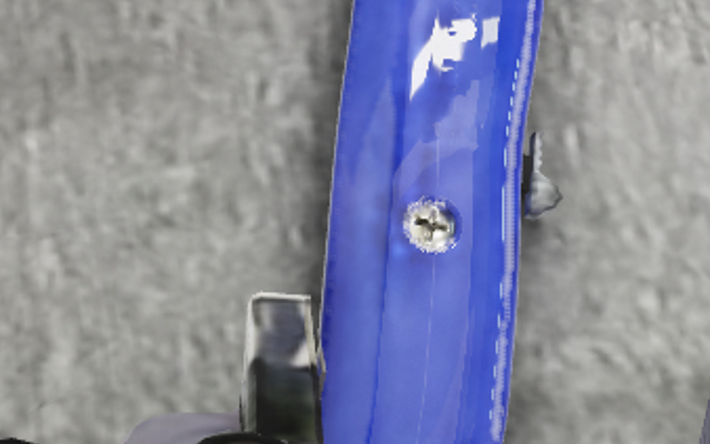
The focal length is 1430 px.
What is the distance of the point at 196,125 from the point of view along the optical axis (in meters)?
0.25

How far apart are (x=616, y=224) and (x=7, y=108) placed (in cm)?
10.7

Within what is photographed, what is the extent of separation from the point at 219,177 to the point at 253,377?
0.10 m

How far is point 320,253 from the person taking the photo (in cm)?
24.4

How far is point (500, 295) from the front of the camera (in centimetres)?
23.1

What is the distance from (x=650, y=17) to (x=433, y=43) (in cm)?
4.5

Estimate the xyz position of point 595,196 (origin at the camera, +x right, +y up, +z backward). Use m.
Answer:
(0.041, 0.004, -0.251)

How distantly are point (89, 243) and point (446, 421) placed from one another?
0.07 meters

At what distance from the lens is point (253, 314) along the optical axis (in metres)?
0.16

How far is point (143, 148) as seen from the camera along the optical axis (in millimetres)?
246

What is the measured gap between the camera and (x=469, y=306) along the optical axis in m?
0.23

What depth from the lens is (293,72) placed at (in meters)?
0.25

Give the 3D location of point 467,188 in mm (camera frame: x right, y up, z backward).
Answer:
(18, 5, -232)

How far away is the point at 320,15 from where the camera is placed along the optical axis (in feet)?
0.83
